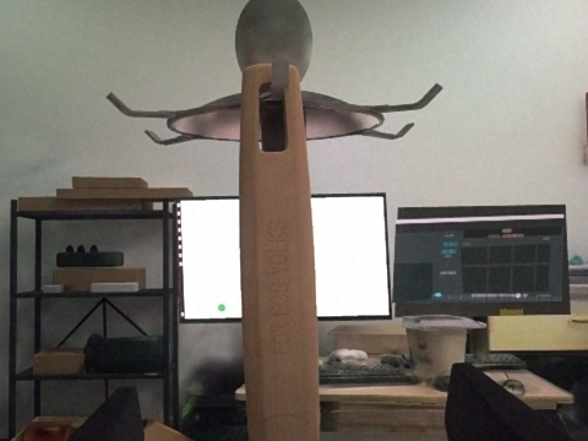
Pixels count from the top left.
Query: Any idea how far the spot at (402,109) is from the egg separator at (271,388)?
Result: 104mm
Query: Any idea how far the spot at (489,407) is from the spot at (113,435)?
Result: 54mm
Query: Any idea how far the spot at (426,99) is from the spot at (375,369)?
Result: 1636mm
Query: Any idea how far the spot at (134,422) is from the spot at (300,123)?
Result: 113mm
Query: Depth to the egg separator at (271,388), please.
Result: 189mm
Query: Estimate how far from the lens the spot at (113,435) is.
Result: 94mm
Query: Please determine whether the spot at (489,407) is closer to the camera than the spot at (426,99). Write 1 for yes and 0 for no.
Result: 1
